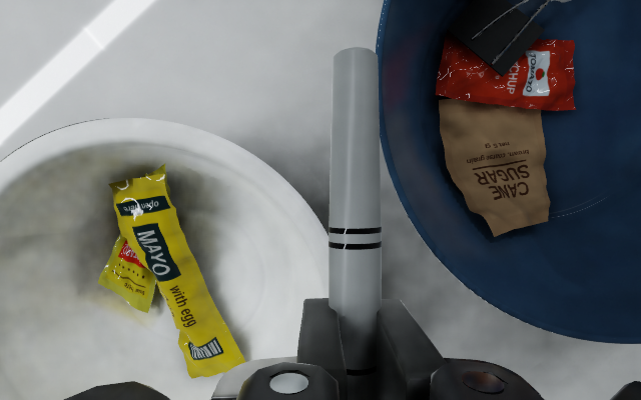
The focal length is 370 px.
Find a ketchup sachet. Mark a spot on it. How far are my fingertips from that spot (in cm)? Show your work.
Where the fingertips would meet: at (352, 340), depth ≈ 8.8 cm
Ketchup sachet: at (461, 76), depth ≈ 16.2 cm
Forward = object depth - fingertip depth = 16.2 - 8.8 = 7.4 cm
Right of the fingertips ≈ 5.5 cm
Down from the fingertips ≈ -8.9 cm
Straight-line distance = √(forward² + right² + down²) = √(7.4² + 5.5² + (-8.9)²) = 12.8 cm
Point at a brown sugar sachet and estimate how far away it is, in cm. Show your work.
Position in the image: (501, 152)
Opposite edges: (447, 169), (543, 162)
Apparent size = √((543 - 447)² + (169 - 162)²) = 96 px
Actual size ≈ 4.6 cm
Distance = focal length × actual size / apparent size = 370 × 4.6 / 96 = 17.7 cm
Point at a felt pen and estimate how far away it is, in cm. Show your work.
Position in the image: (353, 156)
Opposite edges: (328, 223), (381, 223)
Apparent size = 381 - 328 = 53 px
Actual size ≈ 1.1 cm
Distance = focal length × actual size / apparent size = 370 × 1.1 / 53 = 7.7 cm
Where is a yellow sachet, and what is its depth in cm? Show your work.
Position in the image: (209, 354)
Opposite edges: (131, 179), (217, 374)
Apparent size = √((217 - 131)² + (374 - 179)²) = 213 px
Actual size ≈ 10.5 cm
Distance = focal length × actual size / apparent size = 370 × 10.5 / 213 = 18.2 cm
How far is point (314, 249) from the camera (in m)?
0.130
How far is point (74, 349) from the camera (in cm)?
17.4
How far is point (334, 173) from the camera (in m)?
0.079
